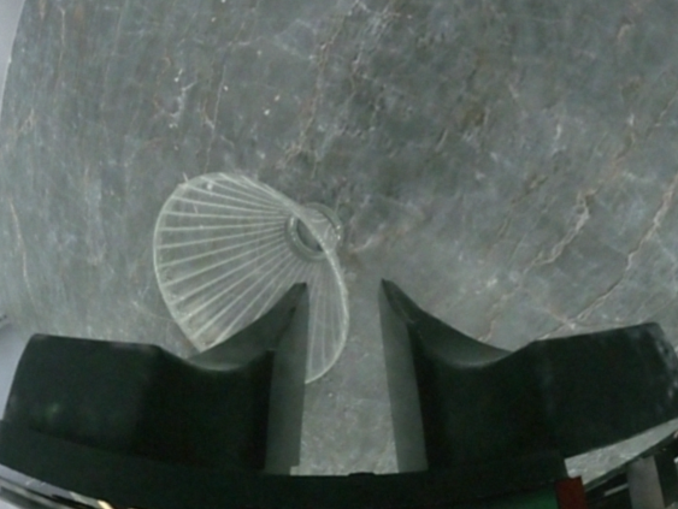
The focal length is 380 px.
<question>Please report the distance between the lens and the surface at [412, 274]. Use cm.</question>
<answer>I'd say 20.7 cm.</answer>
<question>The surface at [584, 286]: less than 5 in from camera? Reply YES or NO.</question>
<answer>NO</answer>
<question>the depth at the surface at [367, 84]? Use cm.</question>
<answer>Maybe 17.8 cm.</answer>
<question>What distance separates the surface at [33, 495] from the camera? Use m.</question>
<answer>Roughly 0.028 m.</answer>
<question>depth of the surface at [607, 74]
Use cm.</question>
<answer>Roughly 13.2 cm.</answer>
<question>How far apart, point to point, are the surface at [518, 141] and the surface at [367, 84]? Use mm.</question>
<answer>Close to 79 mm.</answer>
